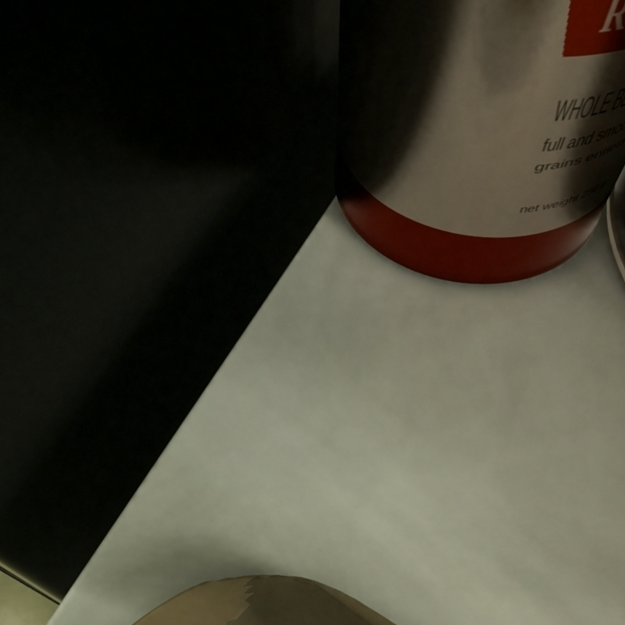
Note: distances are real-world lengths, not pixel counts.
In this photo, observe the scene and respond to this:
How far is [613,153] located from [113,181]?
12.4 centimetres

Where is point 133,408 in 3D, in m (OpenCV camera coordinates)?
(-0.050, 0.027, 0.189)

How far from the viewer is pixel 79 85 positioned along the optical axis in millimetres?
124

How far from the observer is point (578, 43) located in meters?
0.14

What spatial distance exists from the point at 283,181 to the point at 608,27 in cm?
11.6

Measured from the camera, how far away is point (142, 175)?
0.15 m

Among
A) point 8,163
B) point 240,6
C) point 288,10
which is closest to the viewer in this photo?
point 8,163

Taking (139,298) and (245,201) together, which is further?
(245,201)

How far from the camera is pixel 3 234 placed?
0.12 metres

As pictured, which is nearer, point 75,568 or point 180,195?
point 180,195

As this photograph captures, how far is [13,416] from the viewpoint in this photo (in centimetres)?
14.1

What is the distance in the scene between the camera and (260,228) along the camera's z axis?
22.5 cm

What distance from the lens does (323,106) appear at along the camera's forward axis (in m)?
0.24

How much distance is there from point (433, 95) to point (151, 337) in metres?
0.10

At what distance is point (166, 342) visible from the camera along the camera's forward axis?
0.19m

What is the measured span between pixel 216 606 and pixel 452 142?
0.12 m

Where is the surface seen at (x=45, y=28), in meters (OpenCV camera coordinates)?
(-0.044, -0.047, 0.112)

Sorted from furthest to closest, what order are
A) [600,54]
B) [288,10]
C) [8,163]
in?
[288,10] > [600,54] > [8,163]

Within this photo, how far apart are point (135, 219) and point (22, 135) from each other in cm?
4.2

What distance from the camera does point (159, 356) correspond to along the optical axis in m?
0.19

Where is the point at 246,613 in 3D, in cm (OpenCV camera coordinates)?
(-1.0, 4.8, 10.6)

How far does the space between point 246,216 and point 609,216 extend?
0.12 meters

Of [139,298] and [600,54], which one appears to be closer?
[600,54]
